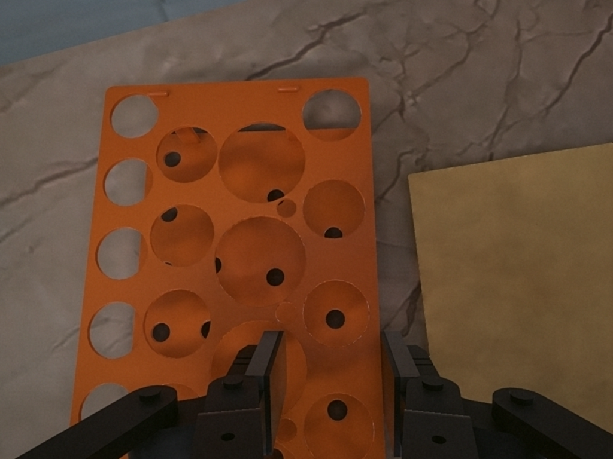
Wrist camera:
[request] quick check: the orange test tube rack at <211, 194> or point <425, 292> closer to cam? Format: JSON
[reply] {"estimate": "orange test tube rack at <211, 194>"}
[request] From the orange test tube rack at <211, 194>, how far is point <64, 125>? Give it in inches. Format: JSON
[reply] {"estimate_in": 4.5}
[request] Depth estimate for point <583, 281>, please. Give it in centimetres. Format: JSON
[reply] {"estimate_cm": 20.2}
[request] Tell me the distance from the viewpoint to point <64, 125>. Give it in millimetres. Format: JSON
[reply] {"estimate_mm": 227}
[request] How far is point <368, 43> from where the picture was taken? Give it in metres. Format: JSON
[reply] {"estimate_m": 0.233}
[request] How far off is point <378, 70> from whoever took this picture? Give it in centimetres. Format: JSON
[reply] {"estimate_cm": 22.9}
